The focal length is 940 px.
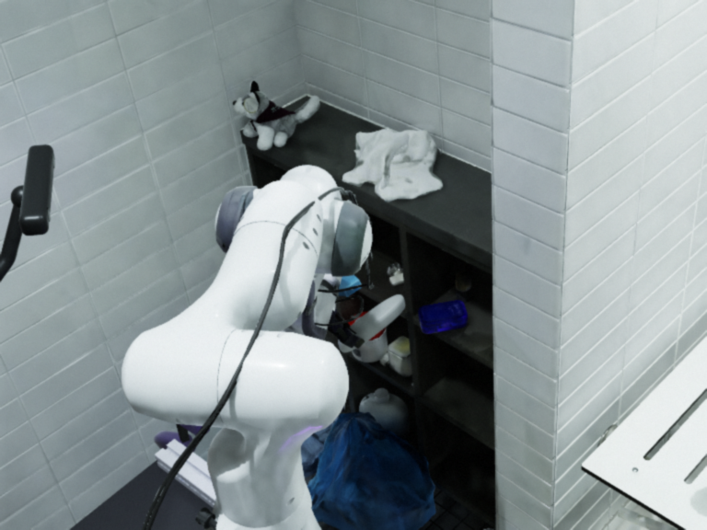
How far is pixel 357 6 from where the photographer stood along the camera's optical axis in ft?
6.61

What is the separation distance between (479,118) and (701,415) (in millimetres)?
764

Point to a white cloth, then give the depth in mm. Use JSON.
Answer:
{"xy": [381, 152], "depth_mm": 1962}

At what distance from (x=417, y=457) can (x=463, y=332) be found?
1.536 ft

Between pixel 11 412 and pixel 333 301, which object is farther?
pixel 11 412

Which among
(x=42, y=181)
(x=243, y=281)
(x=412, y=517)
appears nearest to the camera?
(x=243, y=281)

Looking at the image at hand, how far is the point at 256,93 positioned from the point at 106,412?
84.9 centimetres

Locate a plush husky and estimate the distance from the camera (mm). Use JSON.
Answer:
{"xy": [275, 121], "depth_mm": 2113}

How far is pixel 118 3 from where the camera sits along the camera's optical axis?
1861mm

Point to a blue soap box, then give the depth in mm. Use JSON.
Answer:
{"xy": [435, 311], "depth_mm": 2022}

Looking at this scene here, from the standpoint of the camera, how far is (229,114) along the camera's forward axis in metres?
2.17

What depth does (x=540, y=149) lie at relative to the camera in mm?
1463

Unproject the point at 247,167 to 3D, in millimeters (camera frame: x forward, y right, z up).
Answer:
(2275, -257, 237)

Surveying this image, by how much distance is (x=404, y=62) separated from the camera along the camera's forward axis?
1986 mm

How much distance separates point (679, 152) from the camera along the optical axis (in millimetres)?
1726

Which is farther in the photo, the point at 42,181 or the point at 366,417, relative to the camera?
the point at 366,417

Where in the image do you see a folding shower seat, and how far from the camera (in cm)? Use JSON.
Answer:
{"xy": [664, 486], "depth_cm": 180.9}

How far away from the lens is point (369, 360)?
231.5cm

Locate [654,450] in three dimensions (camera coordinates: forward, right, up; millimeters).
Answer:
(2285, 733, -451)

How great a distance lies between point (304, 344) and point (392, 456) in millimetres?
1348

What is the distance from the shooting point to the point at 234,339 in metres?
1.01
